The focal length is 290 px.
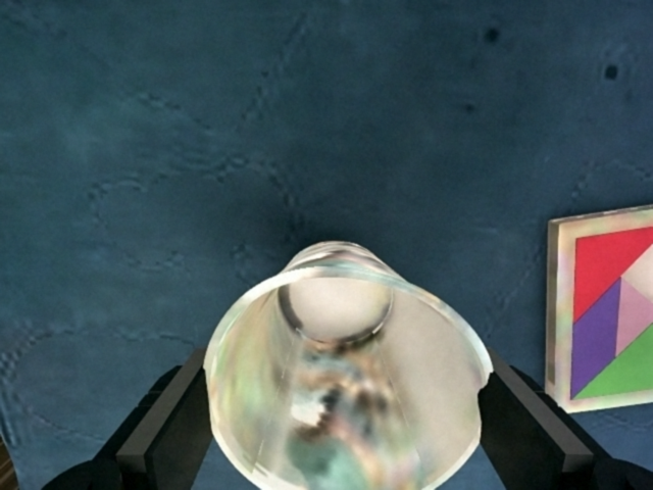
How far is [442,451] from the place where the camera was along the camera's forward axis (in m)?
0.09

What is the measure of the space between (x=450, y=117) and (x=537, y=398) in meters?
0.13

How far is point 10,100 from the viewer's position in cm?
14.3

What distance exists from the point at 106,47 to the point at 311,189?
11.8cm

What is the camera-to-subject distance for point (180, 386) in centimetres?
7.0

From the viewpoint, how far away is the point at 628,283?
6.22 inches

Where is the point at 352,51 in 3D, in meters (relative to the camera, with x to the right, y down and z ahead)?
(0.013, -0.094, 0.140)

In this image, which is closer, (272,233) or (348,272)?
(348,272)

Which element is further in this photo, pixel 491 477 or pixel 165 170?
pixel 491 477

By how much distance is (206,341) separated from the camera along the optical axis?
0.17 meters

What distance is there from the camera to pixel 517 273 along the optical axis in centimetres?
16.5

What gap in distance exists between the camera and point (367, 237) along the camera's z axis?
0.16 metres

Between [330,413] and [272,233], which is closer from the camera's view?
[330,413]

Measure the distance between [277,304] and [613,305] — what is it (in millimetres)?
185

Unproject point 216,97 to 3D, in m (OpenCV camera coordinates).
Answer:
(-0.055, -0.073, 0.144)

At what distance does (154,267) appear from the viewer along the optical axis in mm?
162

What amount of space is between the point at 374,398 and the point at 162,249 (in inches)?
5.23
